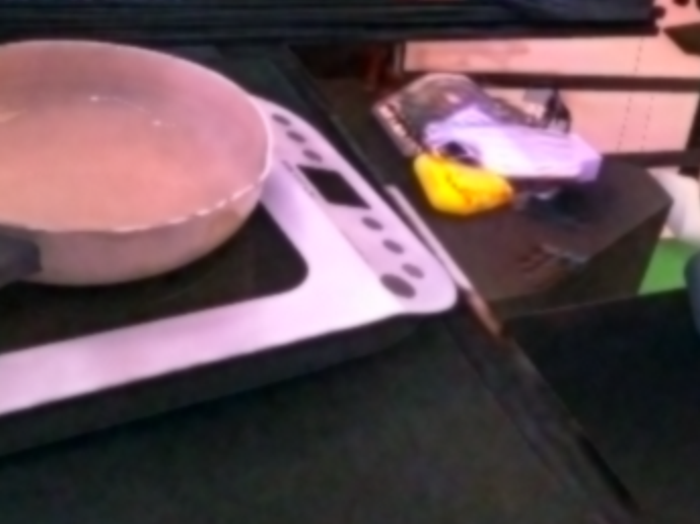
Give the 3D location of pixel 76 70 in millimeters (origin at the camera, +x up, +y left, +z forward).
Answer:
(69, 98, 350)

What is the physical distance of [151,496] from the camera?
0.27 meters

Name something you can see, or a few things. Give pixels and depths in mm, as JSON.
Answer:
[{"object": "toy frying pan", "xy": [80, 116], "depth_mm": 352}]

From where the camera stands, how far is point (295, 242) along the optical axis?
0.32m

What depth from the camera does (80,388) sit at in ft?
0.84

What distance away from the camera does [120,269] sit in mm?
270

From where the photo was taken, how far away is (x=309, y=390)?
12.40 inches

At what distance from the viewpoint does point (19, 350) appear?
26.4cm

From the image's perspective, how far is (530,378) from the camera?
1.104ft

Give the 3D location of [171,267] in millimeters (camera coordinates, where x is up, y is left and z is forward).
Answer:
(-1, 51, 281)

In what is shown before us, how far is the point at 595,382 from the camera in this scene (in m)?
0.68
